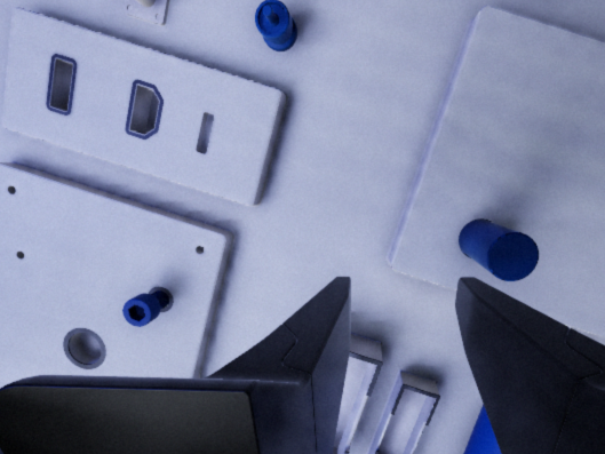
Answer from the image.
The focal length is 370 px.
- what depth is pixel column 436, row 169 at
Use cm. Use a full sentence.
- From where the picture was taken, pixel column 436, row 169 is about 14.7 centimetres away.
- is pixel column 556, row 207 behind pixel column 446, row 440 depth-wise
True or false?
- false
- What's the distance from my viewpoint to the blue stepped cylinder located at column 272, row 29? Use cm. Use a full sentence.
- The distance from the camera to the blue stepped cylinder located at column 272, row 29 is 15.2 centimetres.
